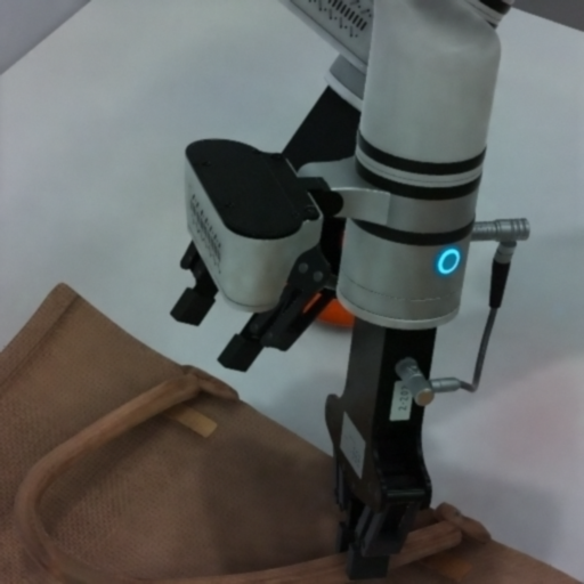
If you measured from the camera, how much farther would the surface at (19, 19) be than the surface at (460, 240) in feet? The camera's distance to the surface at (19, 19) is greater than its distance to the surface at (460, 240) by 2.0 feet.
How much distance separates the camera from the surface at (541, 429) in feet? In camera coordinates, the surface at (541, 429) has a depth of 4.5 feet.
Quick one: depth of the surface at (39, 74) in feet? Looking through the camera, the surface at (39, 74) is about 5.3 feet away.
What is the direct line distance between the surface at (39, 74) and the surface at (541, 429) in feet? The 3D distance between the surface at (39, 74) and the surface at (541, 429) comes to 1.5 feet.
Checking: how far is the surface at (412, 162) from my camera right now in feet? In camera coordinates, the surface at (412, 162) has a depth of 3.3 feet.
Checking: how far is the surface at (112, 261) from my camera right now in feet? The surface at (112, 261) appears at a camera distance of 4.8 feet.
